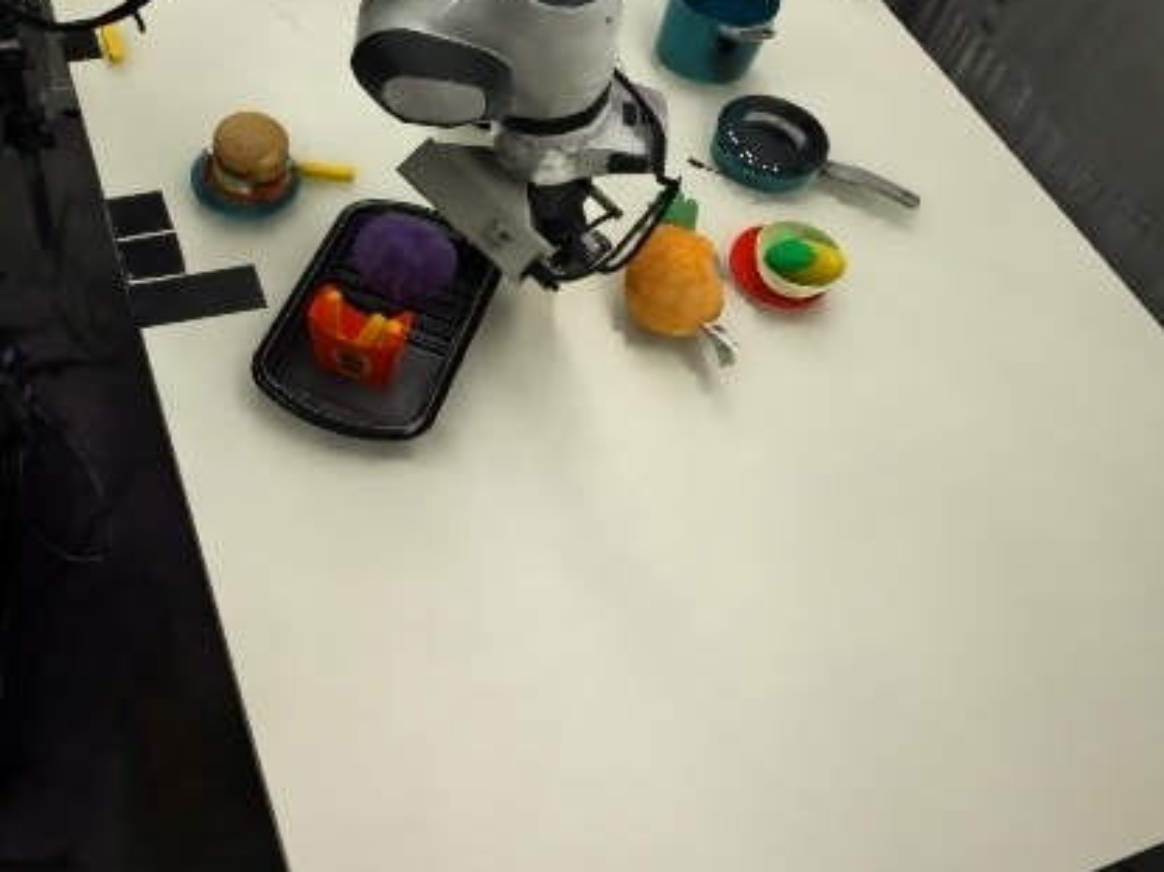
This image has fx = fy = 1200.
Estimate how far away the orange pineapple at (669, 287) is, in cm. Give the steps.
Actual size ≈ 8.4 cm
Opposite edges: (627, 302), (723, 270)
Size in pixels = √((723 − 627)² + (302 − 270)²) = 101 px
Depth = focal length × actual size / size in pixels = 1200 × 8.4 / 101 = 99.8 cm
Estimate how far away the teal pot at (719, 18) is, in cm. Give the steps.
Actual size ≈ 11.5 cm
Opposite edges: (665, 4), (773, 36)
Size in pixels = √((773 − 665)² + (36 − 4)²) = 113 px
Depth = focal length × actual size / size in pixels = 1200 × 11.5 / 113 = 122.1 cm
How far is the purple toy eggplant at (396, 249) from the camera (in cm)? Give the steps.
Actual size ≈ 8.3 cm
Opposite edges: (369, 221), (438, 291)
Size in pixels = √((438 − 369)² + (291 − 221)²) = 98 px
Depth = focal length × actual size / size in pixels = 1200 × 8.3 / 98 = 101.6 cm
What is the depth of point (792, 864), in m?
0.802
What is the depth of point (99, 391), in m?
1.883
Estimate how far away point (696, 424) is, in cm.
100.7
